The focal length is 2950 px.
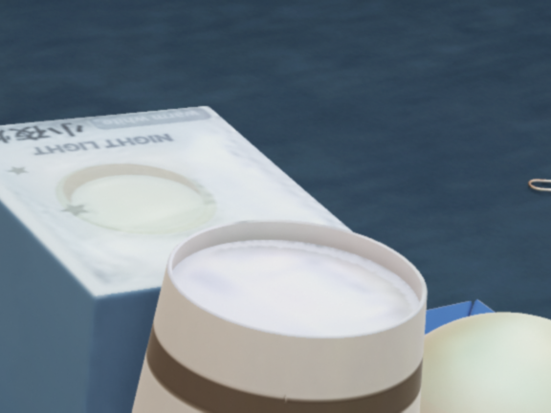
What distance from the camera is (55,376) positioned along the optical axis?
633mm

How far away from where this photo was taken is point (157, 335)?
0.585 meters

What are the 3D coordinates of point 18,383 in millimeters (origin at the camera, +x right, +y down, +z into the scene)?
(-57, 39, 651)

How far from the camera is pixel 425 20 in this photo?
38.11 inches

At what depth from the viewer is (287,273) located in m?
0.599

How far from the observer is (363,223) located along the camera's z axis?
820 millimetres

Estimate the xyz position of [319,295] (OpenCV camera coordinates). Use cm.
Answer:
(0.9, 1.8, 59.2)

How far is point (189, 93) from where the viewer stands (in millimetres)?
891

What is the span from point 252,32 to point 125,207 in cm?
29.6

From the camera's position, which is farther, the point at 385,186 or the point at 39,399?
the point at 385,186

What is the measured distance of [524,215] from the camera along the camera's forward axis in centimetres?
83.6

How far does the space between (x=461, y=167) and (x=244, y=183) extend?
7.92 inches

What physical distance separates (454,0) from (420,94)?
0.087 m

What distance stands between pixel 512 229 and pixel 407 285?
0.755 ft

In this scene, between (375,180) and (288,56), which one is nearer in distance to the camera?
(375,180)

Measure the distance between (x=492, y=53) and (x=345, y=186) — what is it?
126mm

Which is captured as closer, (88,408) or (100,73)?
(88,408)

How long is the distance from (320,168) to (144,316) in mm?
237

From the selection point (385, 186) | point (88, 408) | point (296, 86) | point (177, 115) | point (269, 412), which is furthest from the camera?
point (296, 86)

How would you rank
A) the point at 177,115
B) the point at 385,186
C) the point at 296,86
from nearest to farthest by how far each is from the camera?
the point at 177,115 → the point at 385,186 → the point at 296,86

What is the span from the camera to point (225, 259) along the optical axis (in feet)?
1.975

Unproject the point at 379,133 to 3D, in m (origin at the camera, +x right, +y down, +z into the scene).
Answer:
(0.031, -0.022, 0.878)

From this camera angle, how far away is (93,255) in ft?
2.059
